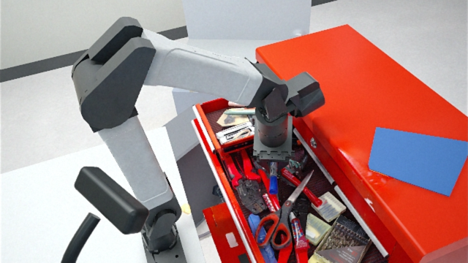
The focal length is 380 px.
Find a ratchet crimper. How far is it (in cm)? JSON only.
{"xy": [255, 196], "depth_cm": 78.5}
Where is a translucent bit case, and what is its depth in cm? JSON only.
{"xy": [328, 212], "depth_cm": 75.0}
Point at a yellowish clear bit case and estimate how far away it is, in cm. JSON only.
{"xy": [314, 226], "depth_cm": 73.1}
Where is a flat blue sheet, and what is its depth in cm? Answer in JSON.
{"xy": [421, 153], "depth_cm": 64.6}
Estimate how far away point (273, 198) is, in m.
0.779
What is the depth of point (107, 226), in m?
0.784
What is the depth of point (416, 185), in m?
0.599
